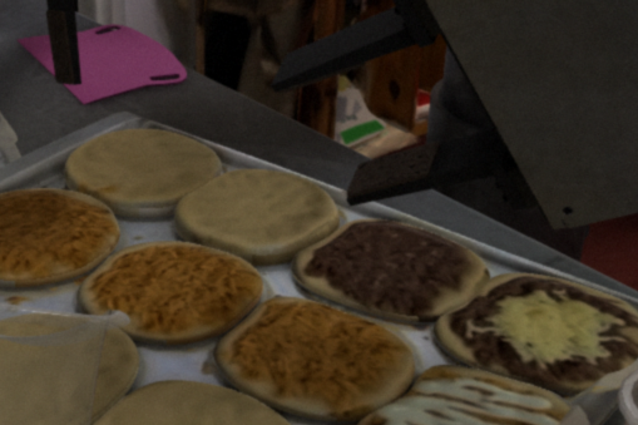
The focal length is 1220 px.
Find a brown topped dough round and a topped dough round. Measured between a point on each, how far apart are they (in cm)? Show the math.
Brown topped dough round: pixel (404, 252), depth ≈ 72.0 cm
Topped dough round: pixel (5, 251), depth ≈ 71.2 cm
Gap across the image ≈ 23.4 cm
Depth gap = 72.0 - 71.2 = 0.8 cm
Total distance = √(gap across the image² + depth gap²) = √(23.4² + 0.8²) = 23.4 cm
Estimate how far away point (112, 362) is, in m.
0.628
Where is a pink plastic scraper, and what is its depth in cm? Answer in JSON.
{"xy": [102, 59], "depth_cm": 99.3}
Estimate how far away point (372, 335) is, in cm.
65.2
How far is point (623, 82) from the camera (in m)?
0.486
